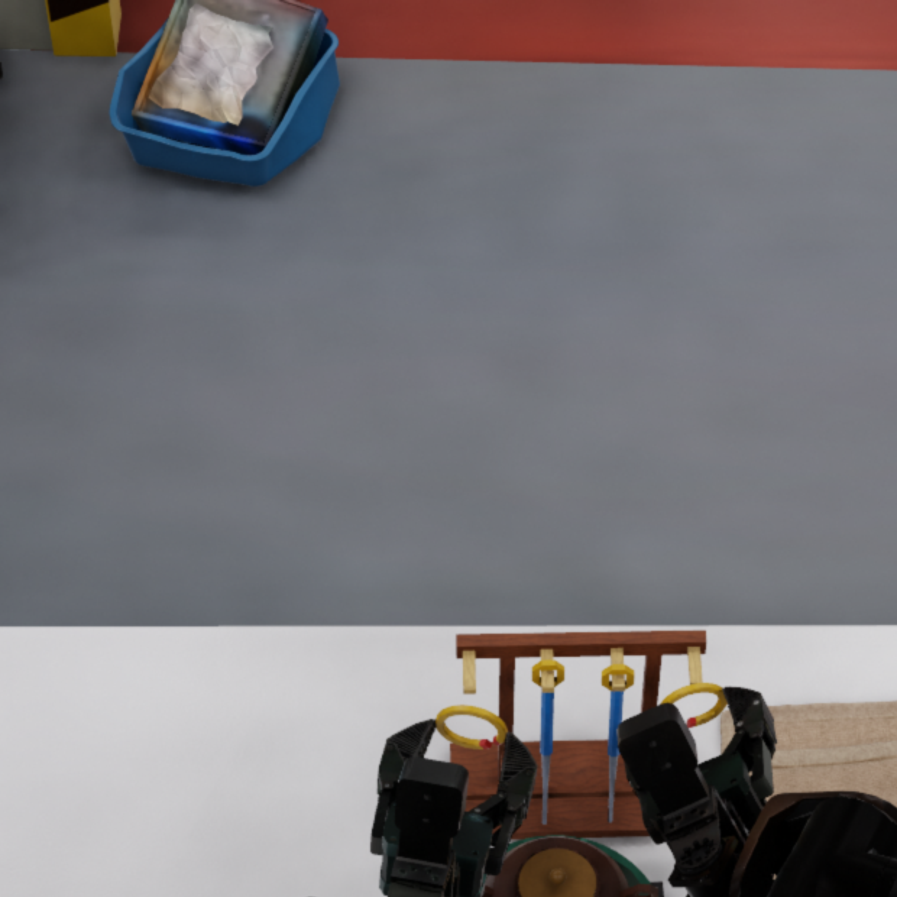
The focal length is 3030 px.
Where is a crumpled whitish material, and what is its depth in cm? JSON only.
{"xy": [216, 88], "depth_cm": 404.6}
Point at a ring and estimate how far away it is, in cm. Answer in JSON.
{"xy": [449, 734], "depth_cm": 239.1}
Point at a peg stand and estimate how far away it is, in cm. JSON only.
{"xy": [518, 643], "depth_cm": 241.2}
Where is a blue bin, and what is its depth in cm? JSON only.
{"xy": [319, 96], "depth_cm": 409.1}
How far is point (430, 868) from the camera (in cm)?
218.0
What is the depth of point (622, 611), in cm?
367.0
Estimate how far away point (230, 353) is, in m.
3.874
